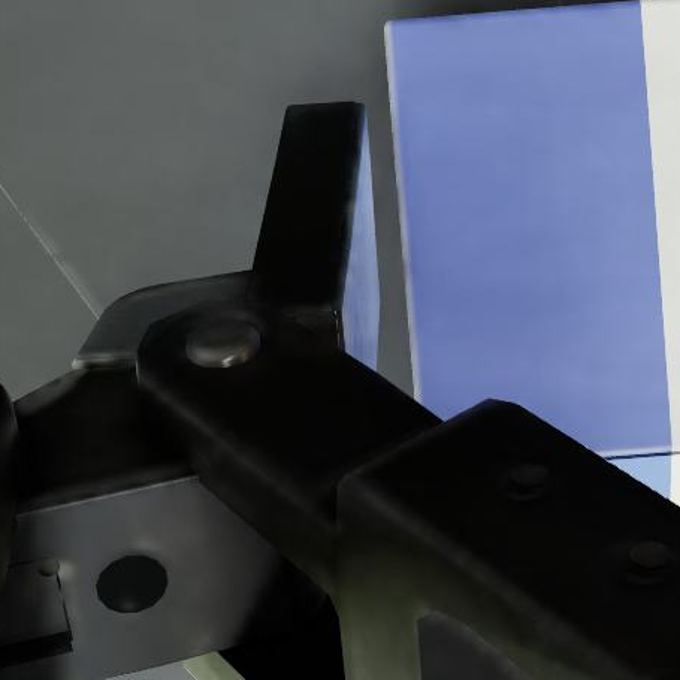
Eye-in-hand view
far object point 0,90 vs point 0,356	Point 0,356
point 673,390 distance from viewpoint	0.164 meters
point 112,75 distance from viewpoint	0.186 meters
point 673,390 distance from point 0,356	0.093 meters
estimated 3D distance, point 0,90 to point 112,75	0.012 meters
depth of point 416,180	0.163 meters
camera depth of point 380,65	0.185 meters
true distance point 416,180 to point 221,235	0.047 meters
